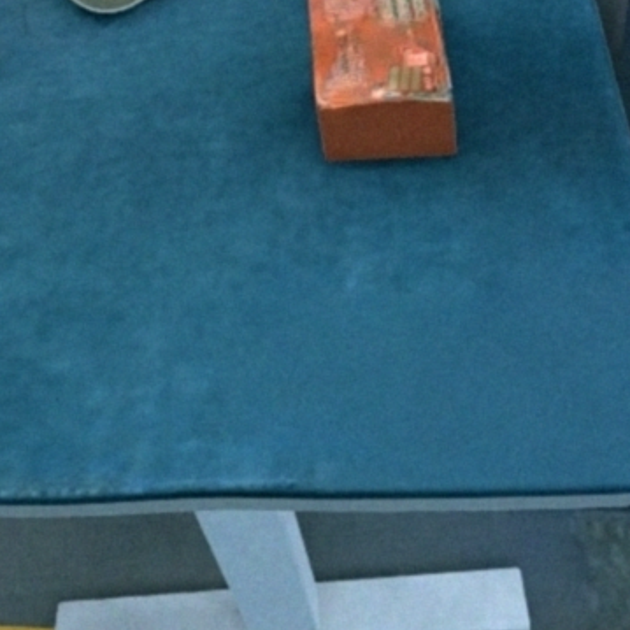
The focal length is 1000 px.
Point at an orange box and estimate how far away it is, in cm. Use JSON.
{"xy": [399, 90], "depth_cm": 63.5}
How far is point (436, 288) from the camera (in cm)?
58.9
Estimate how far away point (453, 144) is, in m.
0.651
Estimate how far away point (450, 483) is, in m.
0.506
